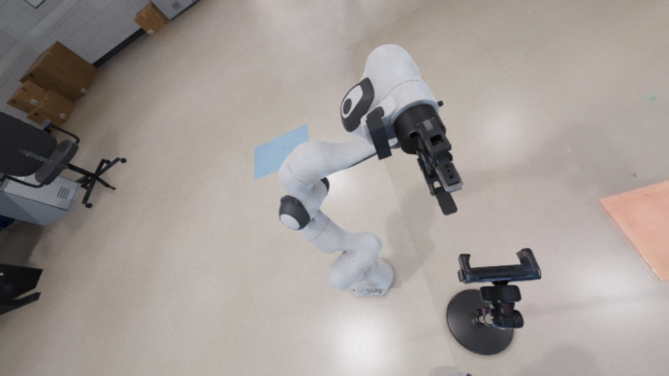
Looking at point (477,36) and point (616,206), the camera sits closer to point (616,206).
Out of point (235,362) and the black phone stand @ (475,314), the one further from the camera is point (235,362).
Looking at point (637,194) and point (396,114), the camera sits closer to point (396,114).
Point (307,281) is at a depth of 140.4 centimetres.
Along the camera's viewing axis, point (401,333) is 111.7 centimetres out.
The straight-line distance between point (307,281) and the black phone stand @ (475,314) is 79.9 centimetres.
